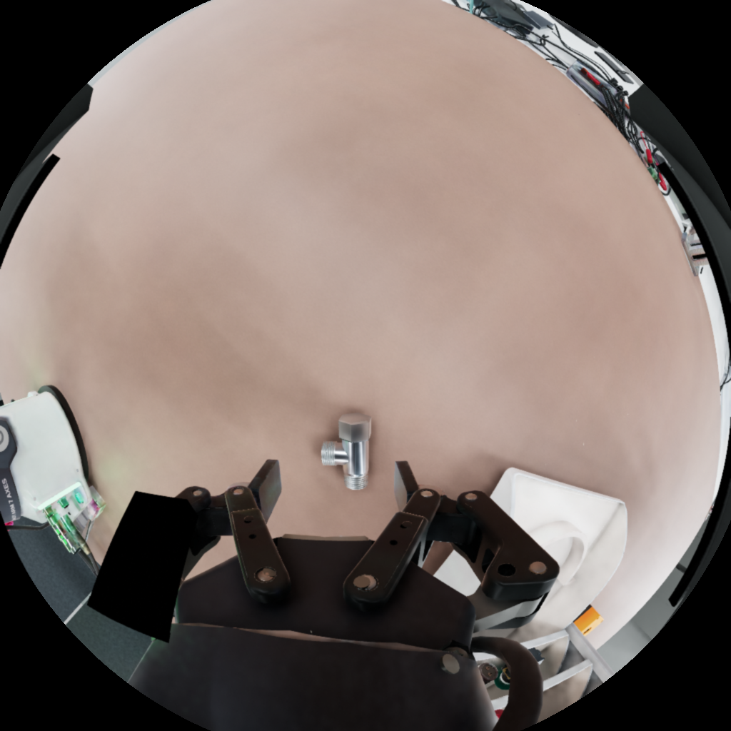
Order the silver metal pipe fitting at 355,441 and the spot at pixel 514,637 by distance to the camera: which is closest?
The nearer one is the silver metal pipe fitting at 355,441.
Taking 50 centimetres as the threshold, is the white curved bracket at 570,568 beyond it from the camera?
No
Range to the spot at pixel 156,284? (in centimeters)
Approximately 19.5 centimetres.
